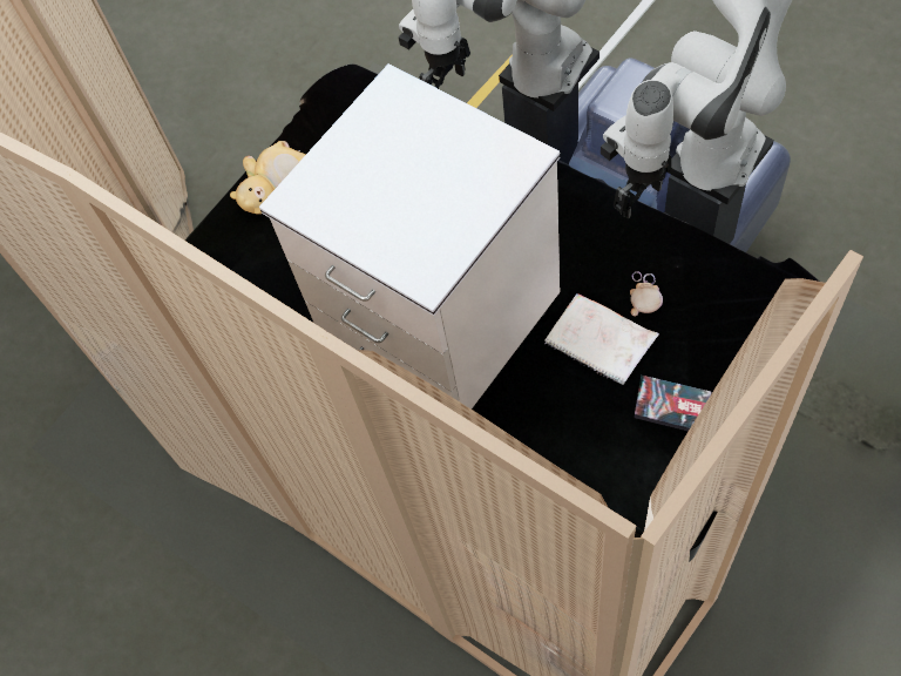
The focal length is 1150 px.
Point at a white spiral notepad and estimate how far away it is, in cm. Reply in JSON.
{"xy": [584, 319], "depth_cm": 259.1}
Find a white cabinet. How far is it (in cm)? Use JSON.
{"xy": [426, 235], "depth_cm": 205.8}
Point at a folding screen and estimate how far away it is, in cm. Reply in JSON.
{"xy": [372, 437], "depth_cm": 178.3}
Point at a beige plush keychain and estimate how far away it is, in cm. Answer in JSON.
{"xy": [644, 291], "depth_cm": 257.0}
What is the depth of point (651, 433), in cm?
246.0
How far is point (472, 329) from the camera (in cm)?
222.0
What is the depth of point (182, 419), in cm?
274.0
